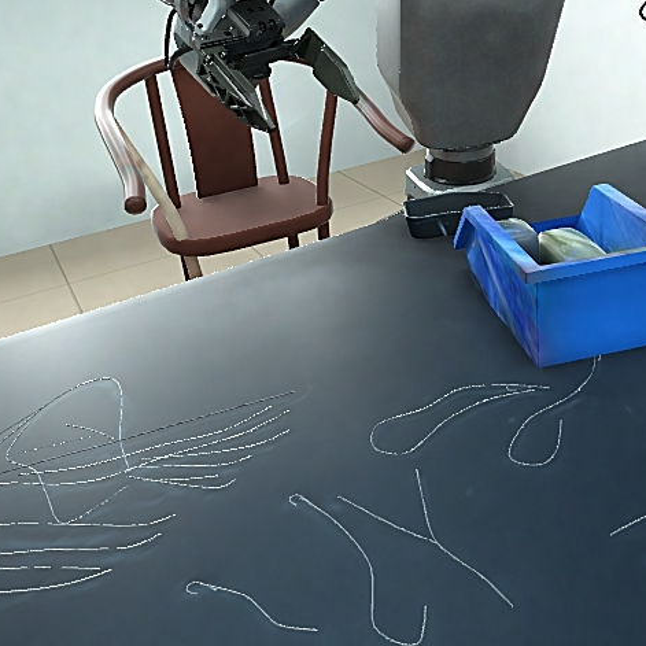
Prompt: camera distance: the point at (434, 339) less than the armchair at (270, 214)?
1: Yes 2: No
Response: 1: Yes

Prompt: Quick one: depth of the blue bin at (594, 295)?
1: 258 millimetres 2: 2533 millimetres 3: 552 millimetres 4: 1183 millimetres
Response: 3: 552 millimetres

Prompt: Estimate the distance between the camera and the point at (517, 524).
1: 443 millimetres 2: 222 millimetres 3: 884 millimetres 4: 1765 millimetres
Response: 1: 443 millimetres

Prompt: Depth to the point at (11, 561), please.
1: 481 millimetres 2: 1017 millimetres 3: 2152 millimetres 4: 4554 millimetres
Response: 1: 481 millimetres

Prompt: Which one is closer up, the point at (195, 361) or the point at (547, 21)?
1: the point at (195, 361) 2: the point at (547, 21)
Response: 1: the point at (195, 361)

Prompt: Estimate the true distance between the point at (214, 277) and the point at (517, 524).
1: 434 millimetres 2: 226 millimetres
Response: 1: 434 millimetres

